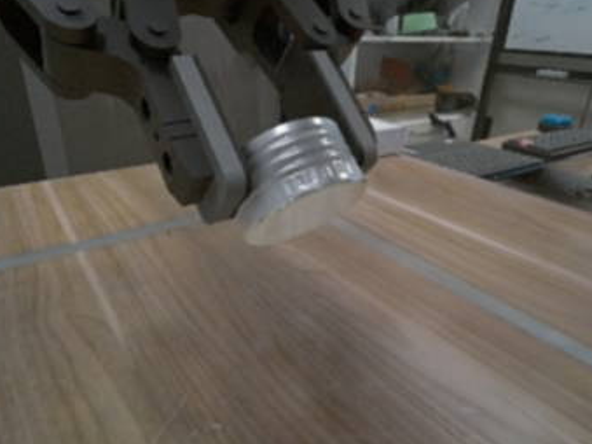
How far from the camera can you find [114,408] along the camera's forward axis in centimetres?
23.4

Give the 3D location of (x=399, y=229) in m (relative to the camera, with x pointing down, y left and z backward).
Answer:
(0.008, -0.108, -0.453)

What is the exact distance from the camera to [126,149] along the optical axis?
5.717 feet

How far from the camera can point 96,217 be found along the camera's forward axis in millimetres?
457

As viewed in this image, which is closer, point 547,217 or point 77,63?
point 77,63

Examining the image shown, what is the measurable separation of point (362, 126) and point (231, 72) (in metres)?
1.915

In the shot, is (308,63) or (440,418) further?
(440,418)

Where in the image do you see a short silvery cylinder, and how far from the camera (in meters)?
(292,187), 0.097 meters

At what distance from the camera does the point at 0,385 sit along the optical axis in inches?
9.66

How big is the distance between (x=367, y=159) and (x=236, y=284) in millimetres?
251

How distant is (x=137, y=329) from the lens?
0.966 ft

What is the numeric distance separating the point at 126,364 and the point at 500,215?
420 millimetres

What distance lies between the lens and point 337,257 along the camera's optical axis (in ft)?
1.295

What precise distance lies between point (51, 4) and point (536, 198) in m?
0.578

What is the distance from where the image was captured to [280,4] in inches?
5.05

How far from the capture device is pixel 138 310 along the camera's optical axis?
1.030 feet

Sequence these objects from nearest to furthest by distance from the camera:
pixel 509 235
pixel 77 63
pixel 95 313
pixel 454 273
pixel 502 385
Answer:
pixel 77 63 → pixel 502 385 → pixel 95 313 → pixel 454 273 → pixel 509 235

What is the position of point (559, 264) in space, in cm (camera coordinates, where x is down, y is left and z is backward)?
(3.9, -24.0, -39.6)
